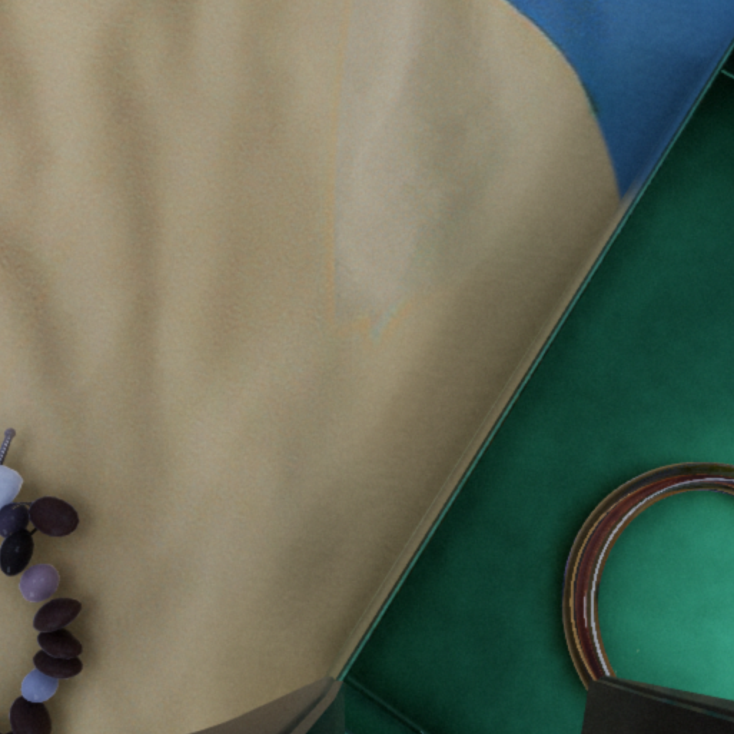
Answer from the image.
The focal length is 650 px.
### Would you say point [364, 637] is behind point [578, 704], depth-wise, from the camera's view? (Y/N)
N

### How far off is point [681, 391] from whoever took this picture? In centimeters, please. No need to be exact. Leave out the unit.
18

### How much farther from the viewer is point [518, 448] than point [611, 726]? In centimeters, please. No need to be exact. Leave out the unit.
11

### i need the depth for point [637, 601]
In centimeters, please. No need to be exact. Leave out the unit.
17

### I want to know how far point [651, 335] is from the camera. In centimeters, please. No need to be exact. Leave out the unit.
18

